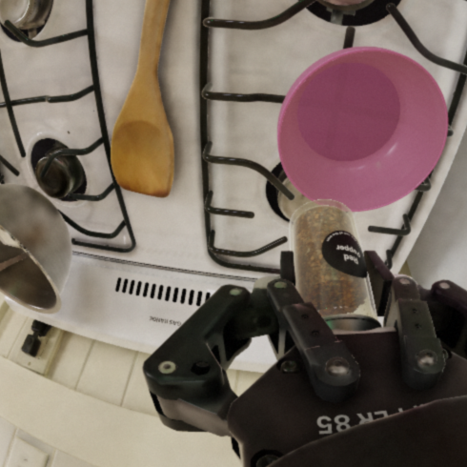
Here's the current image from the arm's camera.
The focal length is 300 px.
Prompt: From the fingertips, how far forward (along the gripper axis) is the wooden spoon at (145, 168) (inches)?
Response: Roughly 4.7 in ahead of the tips.

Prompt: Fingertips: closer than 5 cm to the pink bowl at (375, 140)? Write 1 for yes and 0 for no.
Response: 0

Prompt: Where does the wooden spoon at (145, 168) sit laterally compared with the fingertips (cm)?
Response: Just about 15.8 cm left.

